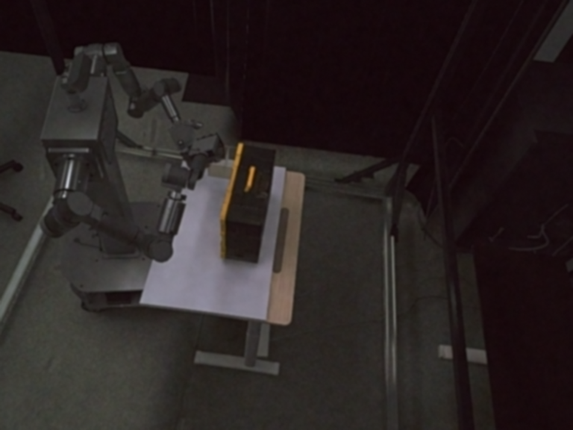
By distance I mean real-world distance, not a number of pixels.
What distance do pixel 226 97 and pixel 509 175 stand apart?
2128 millimetres

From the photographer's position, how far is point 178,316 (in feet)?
8.578

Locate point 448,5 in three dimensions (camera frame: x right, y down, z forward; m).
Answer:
(0.858, -1.111, 2.518)

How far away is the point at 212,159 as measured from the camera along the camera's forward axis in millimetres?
1839

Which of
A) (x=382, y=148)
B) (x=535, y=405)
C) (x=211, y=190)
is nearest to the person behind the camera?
(x=535, y=405)

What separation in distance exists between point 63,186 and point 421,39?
213.2cm

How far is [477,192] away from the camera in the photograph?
2.724 m

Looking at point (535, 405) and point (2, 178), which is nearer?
point (535, 405)

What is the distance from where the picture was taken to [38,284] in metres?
2.636

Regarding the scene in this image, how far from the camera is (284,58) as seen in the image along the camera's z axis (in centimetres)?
286.3

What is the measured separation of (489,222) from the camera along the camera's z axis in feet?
9.608

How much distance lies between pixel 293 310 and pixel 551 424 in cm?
136.1

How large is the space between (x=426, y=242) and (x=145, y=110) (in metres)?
1.932

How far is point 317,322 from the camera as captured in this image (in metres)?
2.682

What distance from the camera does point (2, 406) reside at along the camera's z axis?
89.21 inches

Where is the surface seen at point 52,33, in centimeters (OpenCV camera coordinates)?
(-122.1, -94.9, 247.6)

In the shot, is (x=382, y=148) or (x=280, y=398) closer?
(x=280, y=398)

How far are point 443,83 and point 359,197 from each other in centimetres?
106.4

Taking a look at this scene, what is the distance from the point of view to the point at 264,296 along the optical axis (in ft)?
6.268

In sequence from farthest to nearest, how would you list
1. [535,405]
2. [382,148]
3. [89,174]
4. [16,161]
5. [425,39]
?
1. [382,148]
2. [16,161]
3. [425,39]
4. [535,405]
5. [89,174]

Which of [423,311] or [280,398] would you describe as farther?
[423,311]

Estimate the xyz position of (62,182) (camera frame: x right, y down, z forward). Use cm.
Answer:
(-71.0, -10.3, 150.2)

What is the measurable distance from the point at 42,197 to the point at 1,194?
0.242 meters
